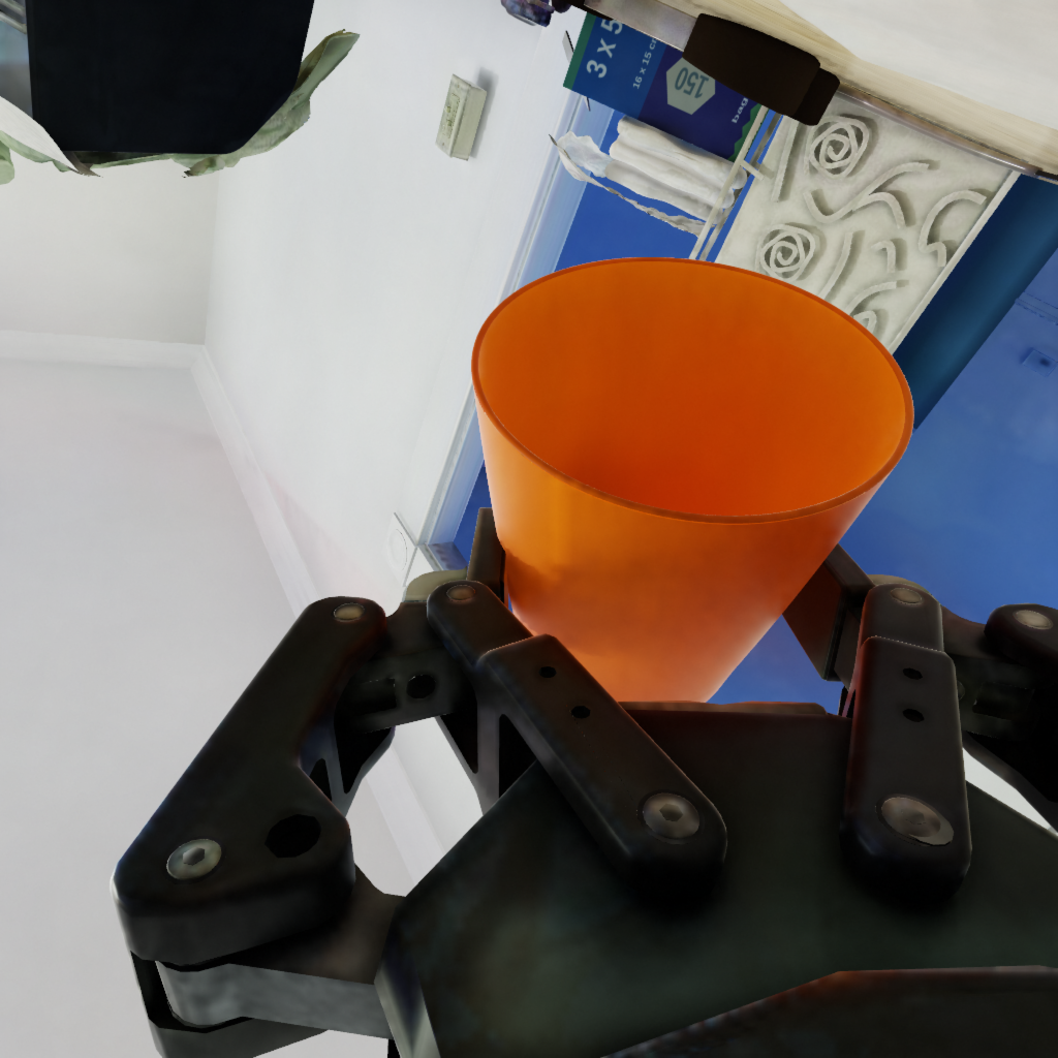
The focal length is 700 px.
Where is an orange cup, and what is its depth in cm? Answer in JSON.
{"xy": [638, 381], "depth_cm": 16.7}
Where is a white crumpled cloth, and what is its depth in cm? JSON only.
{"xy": [603, 164], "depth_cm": 66.6}
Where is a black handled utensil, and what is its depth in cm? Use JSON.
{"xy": [725, 56], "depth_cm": 38.8}
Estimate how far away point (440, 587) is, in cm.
12.1
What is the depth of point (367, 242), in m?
1.686
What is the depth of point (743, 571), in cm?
10.8
